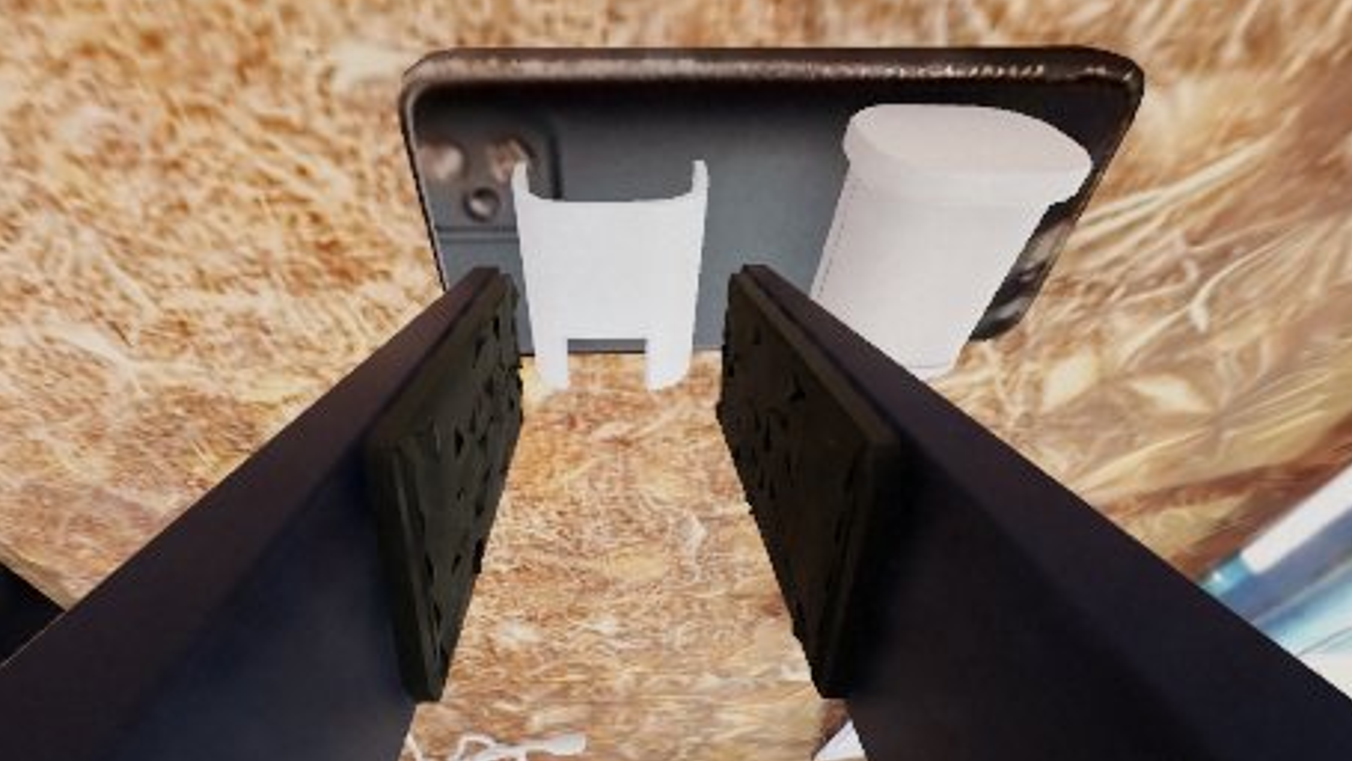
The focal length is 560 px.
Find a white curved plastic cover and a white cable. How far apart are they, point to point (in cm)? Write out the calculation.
White curved plastic cover: at (589, 274), depth ≈ 12.7 cm
White cable: at (563, 741), depth ≈ 43.3 cm
Offset in the image plane ≈ 30.9 cm
Depth offset = 43.3 − 12.7 = 30.6 cm
Straight-line distance = √(offset in the image plane² + depth offset²) = √(30.9² + 30.6²) = 43.5 cm
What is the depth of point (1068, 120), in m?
0.129
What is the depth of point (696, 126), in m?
0.129
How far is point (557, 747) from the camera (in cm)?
43.4
